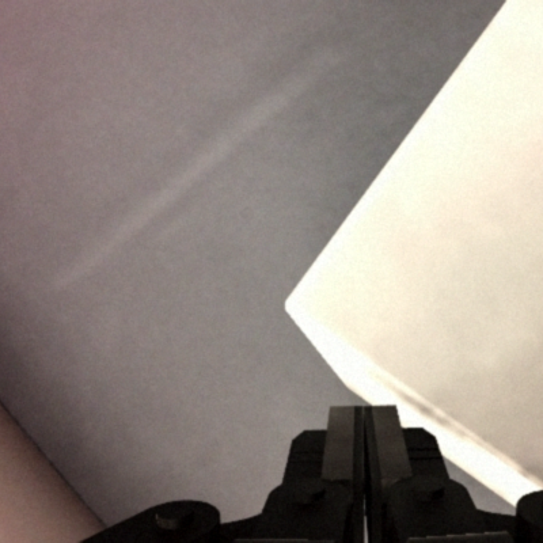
<question>How far is pixel (270,128) from the tool's pointing line, up or down, in the wrist camera image?</question>
<answer>7.0 cm up</answer>
<question>How far does the TCP still need to travel forward to reach the level of pixel (270,128)?</question>
<answer>28.2 cm</answer>
<question>What's the lateral misalignment of pixel (75,219) relative to the jaws?</question>
<answer>15.0 cm to the left</answer>
<question>From the tips of the fingers, how far forward along the approach axis is pixel (75,219)?</question>
<answer>26.7 cm</answer>
